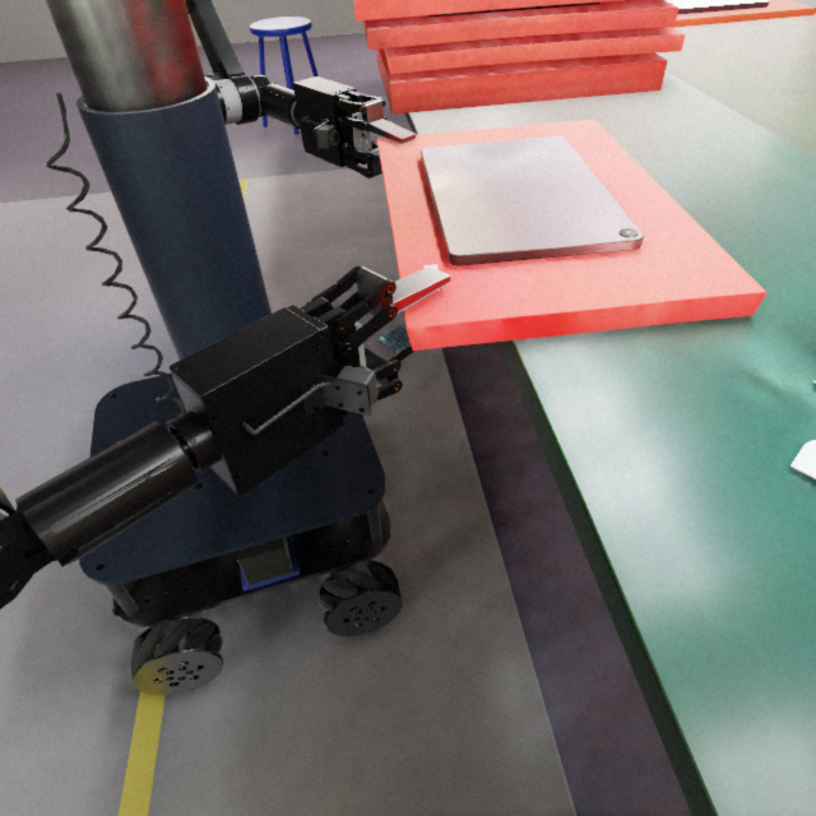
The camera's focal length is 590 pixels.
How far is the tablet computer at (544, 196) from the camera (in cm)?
56.3
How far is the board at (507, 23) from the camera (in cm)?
81.8
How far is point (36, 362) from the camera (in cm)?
170.7
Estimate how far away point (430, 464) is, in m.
1.353
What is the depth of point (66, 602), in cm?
114.0
